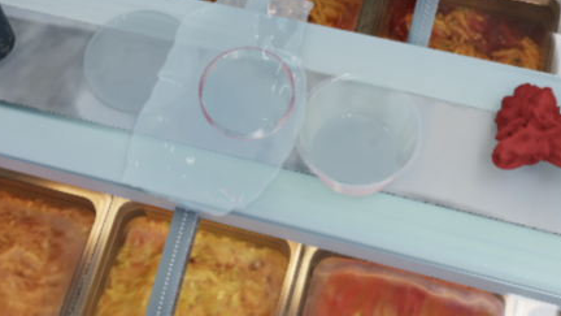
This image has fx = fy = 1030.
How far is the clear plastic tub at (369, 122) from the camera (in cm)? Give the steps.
Actual size ≈ 14.5 cm
Edge pixels: (314, 87), (402, 175)
Size in the image = √((402 - 314)² + (175 - 87)²) = 124 px
Depth = focal length · actual size / size in the image = 1030 · 14.5 / 124 = 120.4 cm
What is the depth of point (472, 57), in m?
1.263
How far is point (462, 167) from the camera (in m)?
1.196
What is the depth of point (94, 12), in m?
1.329
